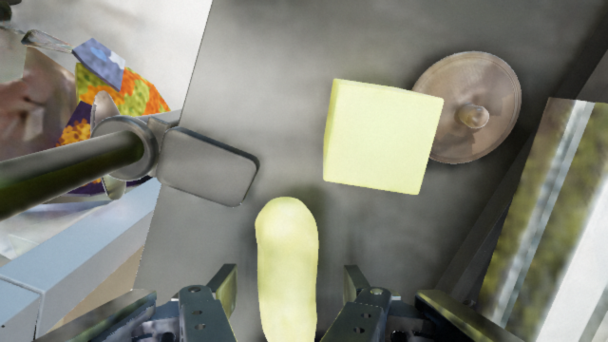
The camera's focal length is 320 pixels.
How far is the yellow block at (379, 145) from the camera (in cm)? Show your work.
Physical size ≈ 3.0 cm
Opposite edges: (372, 188), (389, 86)
Size in the image = √((389 − 372)² + (188 − 86)²) = 103 px
Distance = focal length × physical size / size in the image = 320 × 3.0 / 103 = 9.3 cm
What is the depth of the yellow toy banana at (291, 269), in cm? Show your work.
Physical size ≈ 2.9 cm
Opposite edges: (257, 269), (317, 269)
Size in the image = 317 − 257 = 60 px
Distance = focal length × physical size / size in the image = 320 × 2.9 / 60 = 15.5 cm
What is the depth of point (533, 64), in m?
0.138
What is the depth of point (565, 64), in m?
0.138
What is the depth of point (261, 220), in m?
0.138
